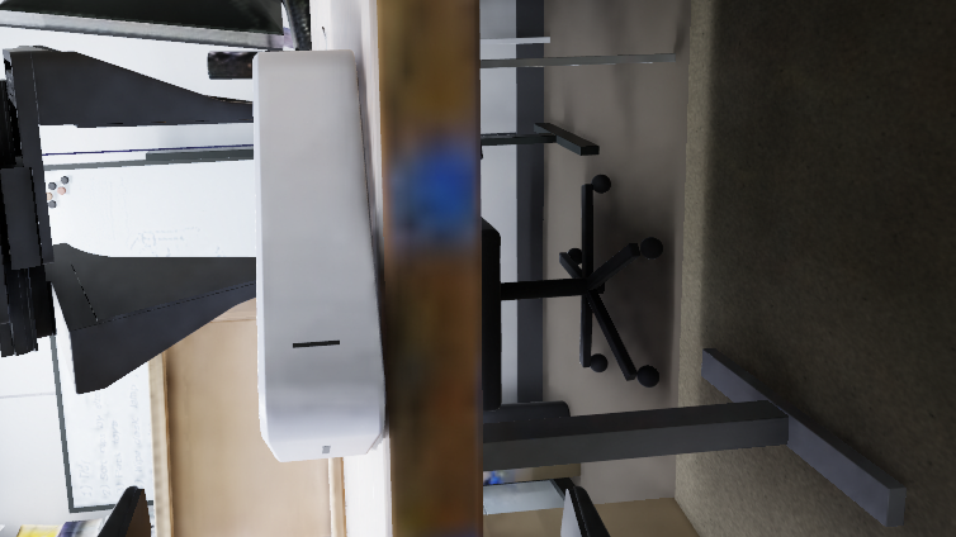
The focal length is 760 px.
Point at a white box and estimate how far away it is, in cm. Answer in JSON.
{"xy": [342, 353], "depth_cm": 16.4}
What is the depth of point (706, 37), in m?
1.648
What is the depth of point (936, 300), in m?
1.077
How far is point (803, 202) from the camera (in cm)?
135.4
